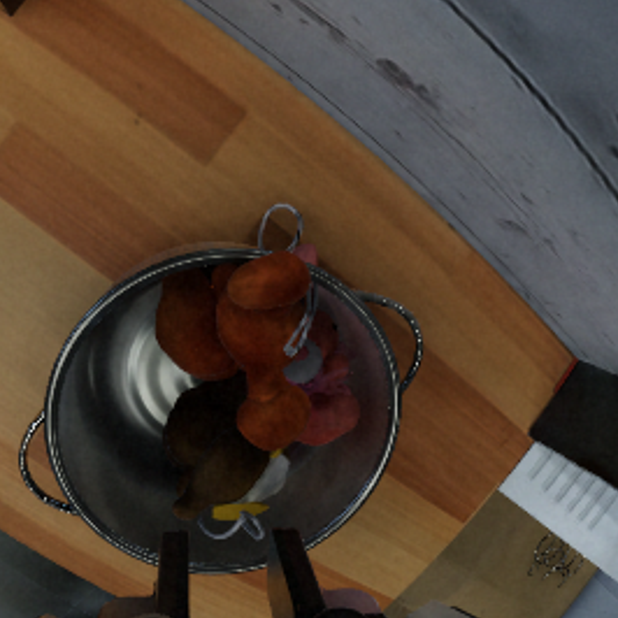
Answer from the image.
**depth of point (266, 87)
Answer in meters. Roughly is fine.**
0.22 meters

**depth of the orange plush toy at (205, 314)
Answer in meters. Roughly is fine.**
0.19 meters

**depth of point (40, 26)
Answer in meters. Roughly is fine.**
0.18 meters

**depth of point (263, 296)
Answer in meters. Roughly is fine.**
0.16 meters

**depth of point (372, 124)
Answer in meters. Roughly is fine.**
0.20 meters

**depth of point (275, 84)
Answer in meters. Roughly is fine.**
0.22 meters

